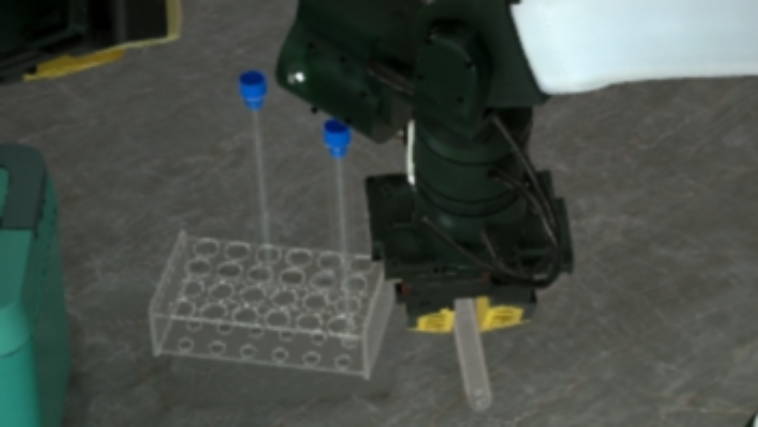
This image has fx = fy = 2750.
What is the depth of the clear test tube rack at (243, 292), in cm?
161.9
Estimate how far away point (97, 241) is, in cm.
170.4
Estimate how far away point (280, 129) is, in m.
1.79
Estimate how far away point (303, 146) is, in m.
1.78
